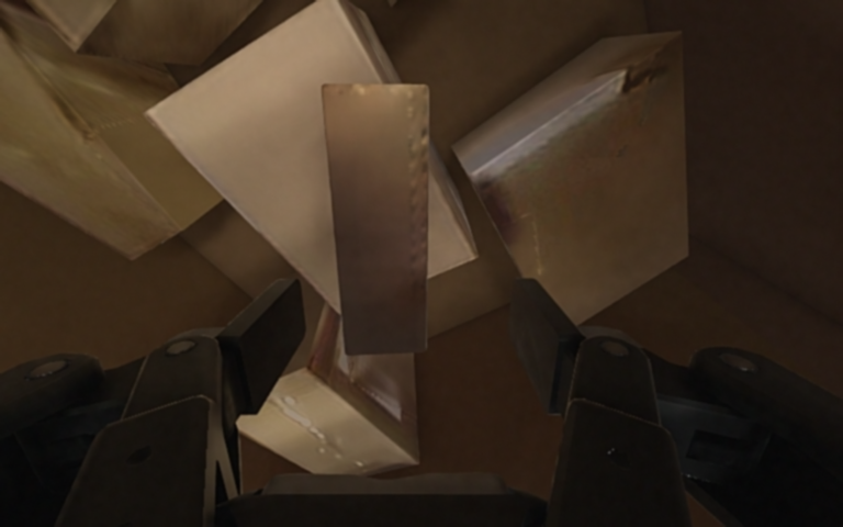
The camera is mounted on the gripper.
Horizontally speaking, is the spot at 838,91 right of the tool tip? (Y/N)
Y

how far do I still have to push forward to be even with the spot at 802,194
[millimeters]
Approx. 158 millimeters

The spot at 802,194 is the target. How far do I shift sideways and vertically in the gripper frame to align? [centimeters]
31.4 centimeters to the right, 1.9 centimeters up

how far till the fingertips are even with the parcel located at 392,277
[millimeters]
Approx. 44 millimeters

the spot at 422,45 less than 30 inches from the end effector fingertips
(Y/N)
Y

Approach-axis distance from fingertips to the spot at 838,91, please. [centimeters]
Approx. 12.2 centimeters

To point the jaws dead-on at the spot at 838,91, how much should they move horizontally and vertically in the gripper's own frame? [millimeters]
269 millimeters to the right, 87 millimeters up

